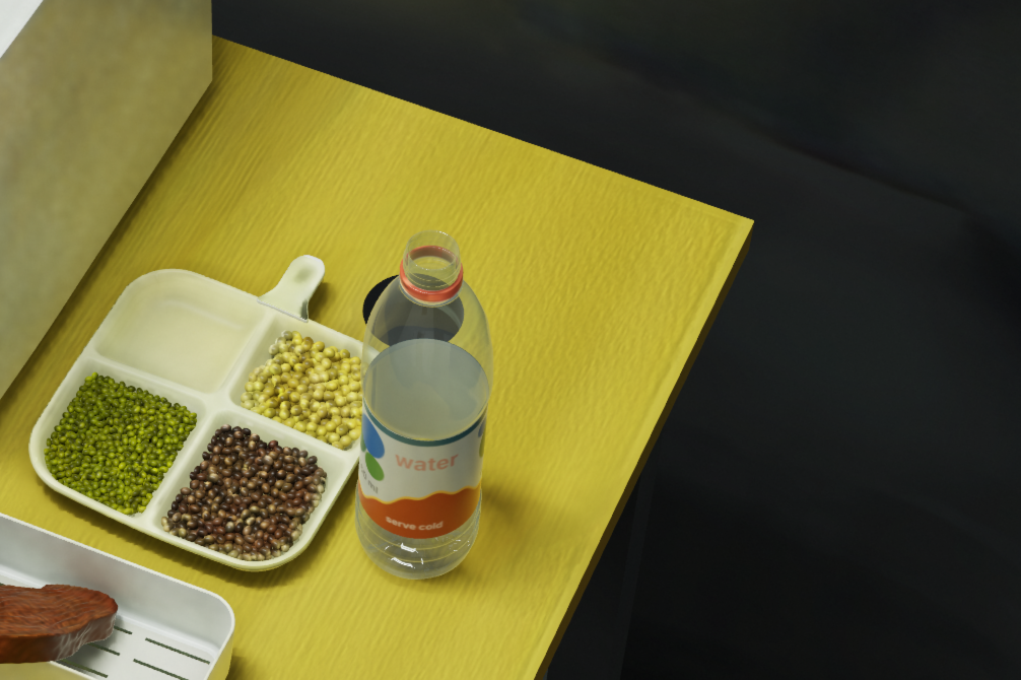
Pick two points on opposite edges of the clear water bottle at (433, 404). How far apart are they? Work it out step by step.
Actual span ≈ 6.2 cm
Edge pixels: (362, 402), (488, 407)
Apparent span = √((488 − 362)² + (407 − 402)²) = 126 px
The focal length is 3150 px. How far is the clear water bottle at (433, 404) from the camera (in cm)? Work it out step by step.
Distance from the camera = focal length × actual span ÷ apparent span = 3150 × 6.2 ÷ 126 = 155.0 cm
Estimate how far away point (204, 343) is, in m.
1.712
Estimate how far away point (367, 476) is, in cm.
157.3
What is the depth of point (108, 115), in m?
1.672
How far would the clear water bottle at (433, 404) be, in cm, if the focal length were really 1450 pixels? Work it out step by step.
Distance from the camera = focal length × actual span ÷ apparent span = 1450 × 6.2 ÷ 126 = 71.3 cm
